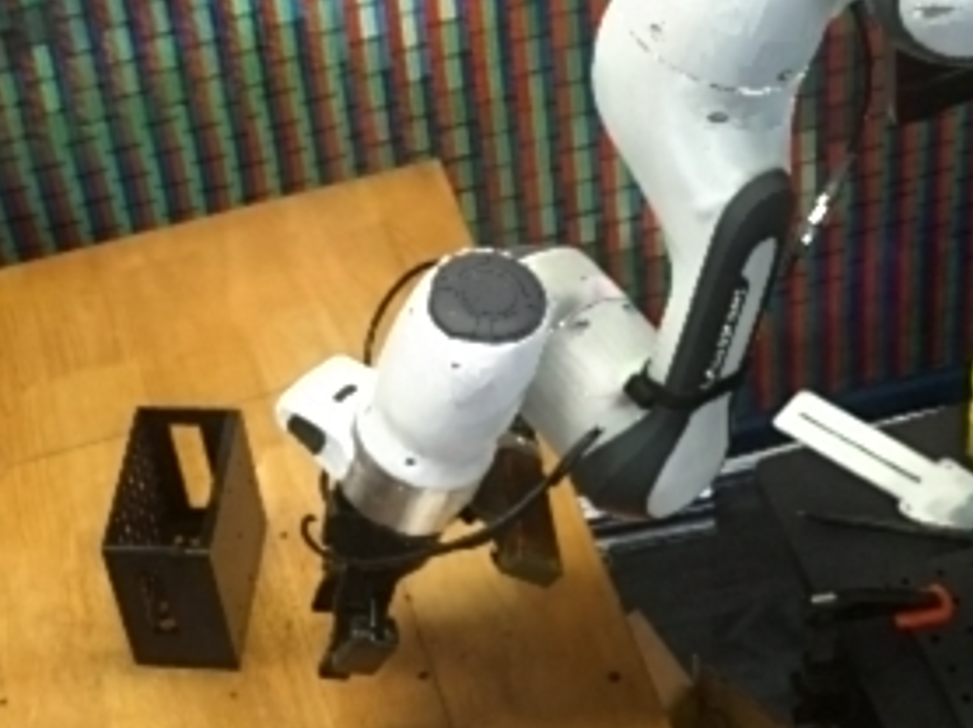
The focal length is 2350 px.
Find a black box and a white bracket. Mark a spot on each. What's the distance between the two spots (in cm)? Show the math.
Black box: at (225, 572), depth ≈ 164.2 cm
White bracket: at (953, 509), depth ≈ 166.8 cm
Difference in the image plane ≈ 51.8 cm
Depth difference = 166.8 − 164.2 = 2.6 cm
Total distance = √(difference in the image plane² + depth difference²) = √(51.8² + 2.6²) = 51.9 cm
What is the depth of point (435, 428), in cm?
137.7
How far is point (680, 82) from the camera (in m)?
1.246
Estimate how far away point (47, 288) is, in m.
2.011
